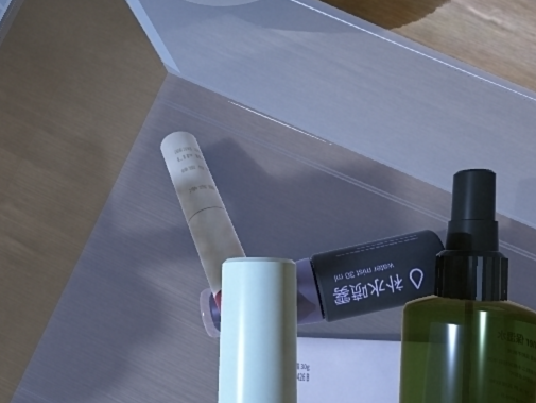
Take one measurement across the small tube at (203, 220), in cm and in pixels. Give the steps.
True span ≈ 1.4 cm
Opposite edges: (189, 226), (227, 212)
Span in pixels = √((227 − 189)² + (226 − 212)²) = 40 px
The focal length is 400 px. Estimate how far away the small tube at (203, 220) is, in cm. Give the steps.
Depth = focal length × true span ÷ span in pixels = 400 × 1.4 ÷ 40 = 14.0 cm
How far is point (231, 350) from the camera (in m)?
0.07
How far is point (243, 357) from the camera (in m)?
0.07
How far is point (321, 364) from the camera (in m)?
0.16
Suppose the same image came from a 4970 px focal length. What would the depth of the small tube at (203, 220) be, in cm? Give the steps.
Depth = focal length × true span ÷ span in pixels = 4970 × 1.4 ÷ 40 = 173.9 cm
